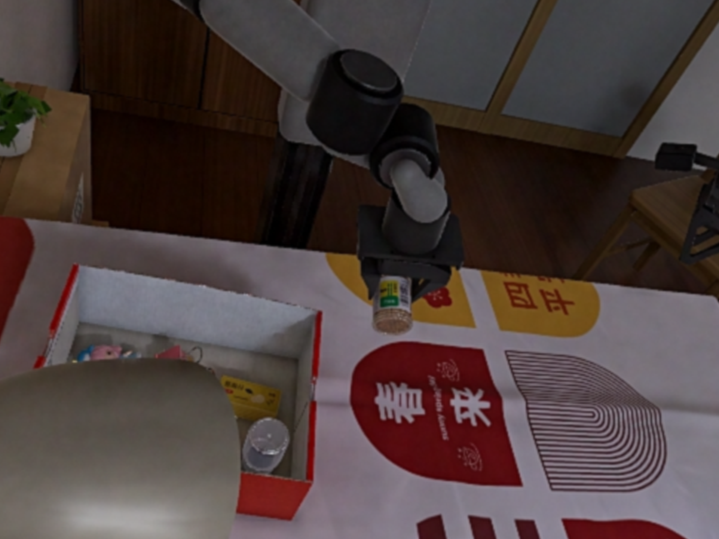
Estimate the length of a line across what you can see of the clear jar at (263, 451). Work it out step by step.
Physical size: about 5.7 cm
Endpoints: (257, 470), (274, 418)
Size in pixels = sqrt((274 - 257)^2 + (470 - 418)^2) = 55 px
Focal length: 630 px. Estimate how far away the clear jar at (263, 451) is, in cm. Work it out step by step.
Depth = focal length * physical size / size in pixels = 630 * 5.7 / 55 = 65.3 cm
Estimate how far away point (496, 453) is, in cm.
78.0
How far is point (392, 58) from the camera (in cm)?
92.3
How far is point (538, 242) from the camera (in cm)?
247.6
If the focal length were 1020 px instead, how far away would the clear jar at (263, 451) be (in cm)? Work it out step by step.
Depth = focal length * physical size / size in pixels = 1020 * 5.7 / 55 = 105.7 cm
